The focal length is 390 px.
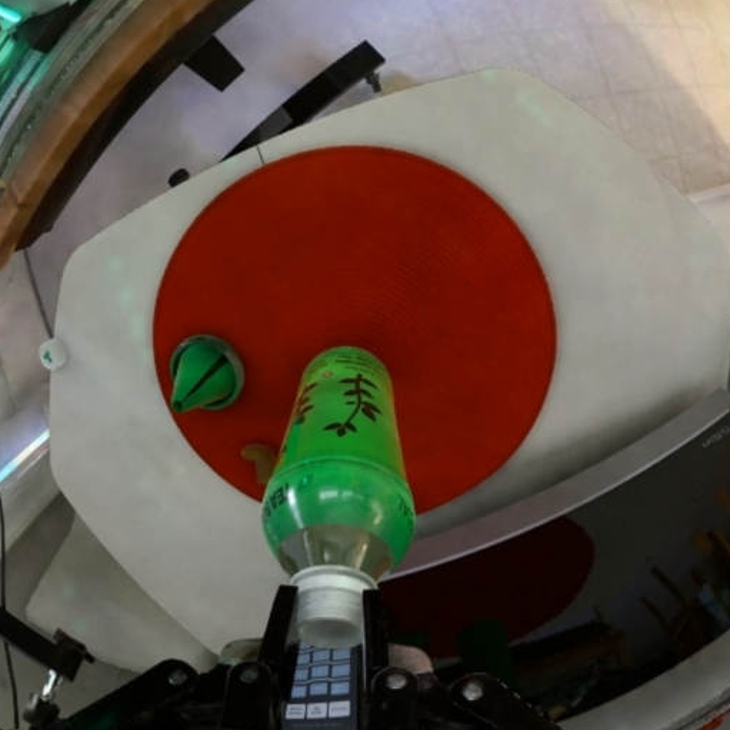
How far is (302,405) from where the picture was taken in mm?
217

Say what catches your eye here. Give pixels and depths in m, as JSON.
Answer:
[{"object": "green cone", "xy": [202, 370], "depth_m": 0.300}, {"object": "green bottle", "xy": [347, 463], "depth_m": 0.151}]

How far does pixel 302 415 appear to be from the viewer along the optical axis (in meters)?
0.202

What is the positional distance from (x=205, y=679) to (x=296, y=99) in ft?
3.123

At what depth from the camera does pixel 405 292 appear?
31.2 centimetres

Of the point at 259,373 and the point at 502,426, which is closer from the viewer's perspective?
the point at 259,373

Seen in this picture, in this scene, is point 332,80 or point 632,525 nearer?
point 632,525

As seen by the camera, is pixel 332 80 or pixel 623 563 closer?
pixel 623 563

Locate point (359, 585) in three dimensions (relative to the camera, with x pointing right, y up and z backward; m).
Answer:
(-0.002, -0.076, -0.120)

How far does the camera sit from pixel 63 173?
0.281 meters

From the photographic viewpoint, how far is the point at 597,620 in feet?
0.723

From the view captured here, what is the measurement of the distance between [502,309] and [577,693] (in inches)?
12.40

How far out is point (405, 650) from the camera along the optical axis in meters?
0.094

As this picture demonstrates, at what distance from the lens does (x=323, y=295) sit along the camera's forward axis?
312 mm

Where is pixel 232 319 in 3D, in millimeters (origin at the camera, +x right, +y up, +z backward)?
(-114, 38, -320)

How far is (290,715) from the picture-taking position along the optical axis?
243 mm

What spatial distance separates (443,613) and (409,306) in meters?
0.273
